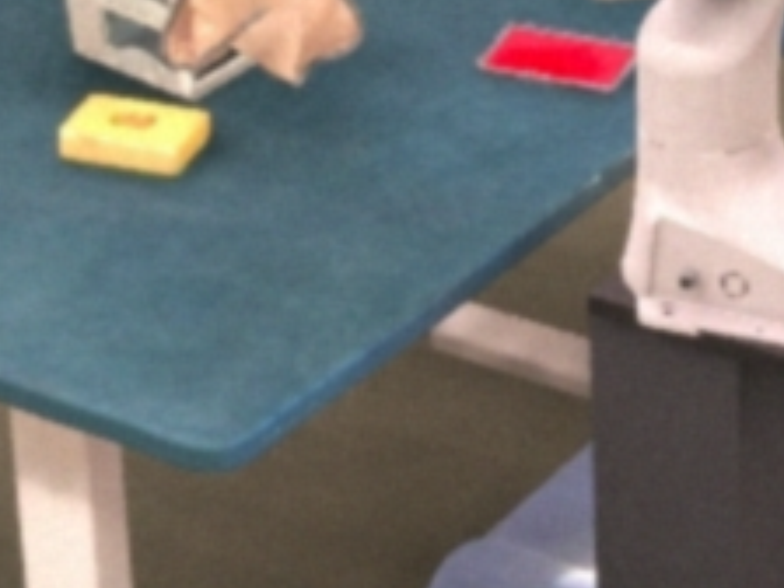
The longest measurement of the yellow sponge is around 0.12 metres.
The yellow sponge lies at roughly 4.45 metres from the camera.
